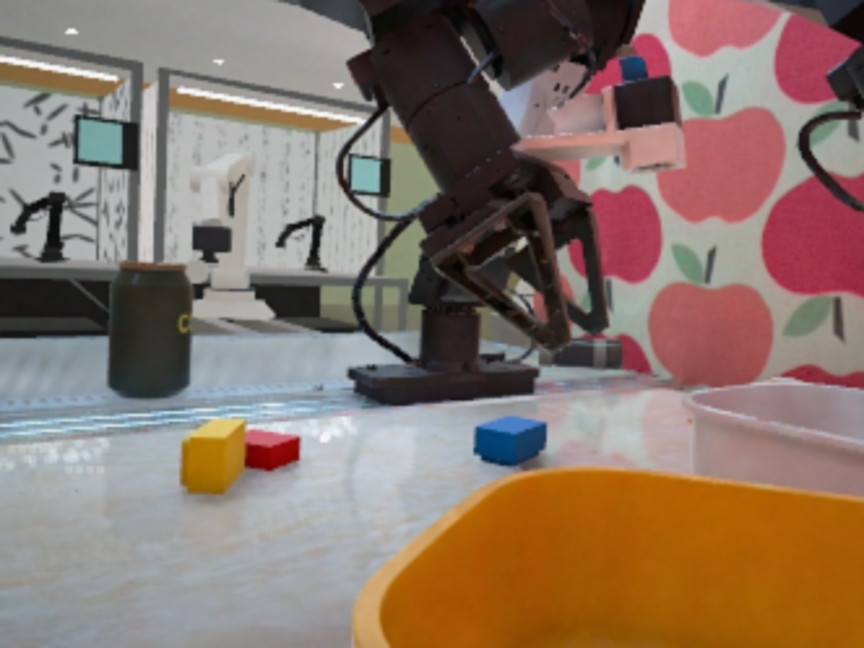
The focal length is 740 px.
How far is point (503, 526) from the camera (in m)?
0.240
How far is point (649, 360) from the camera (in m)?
0.982
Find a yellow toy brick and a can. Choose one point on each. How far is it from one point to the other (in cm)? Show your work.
Yellow toy brick: pixel (212, 446), depth ~ 41.0 cm
Can: pixel (134, 370), depth ~ 62.0 cm
Gap across the image ~ 15.4 cm
Depth gap = 62.0 - 41.0 = 21.0 cm
Total distance = sqrt(gap across the image**2 + depth gap**2) = sqrt(15.4**2 + 21.0**2) = 26.0 cm
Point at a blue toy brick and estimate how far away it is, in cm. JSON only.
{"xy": [516, 438], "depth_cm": 49.4}
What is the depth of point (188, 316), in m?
0.649
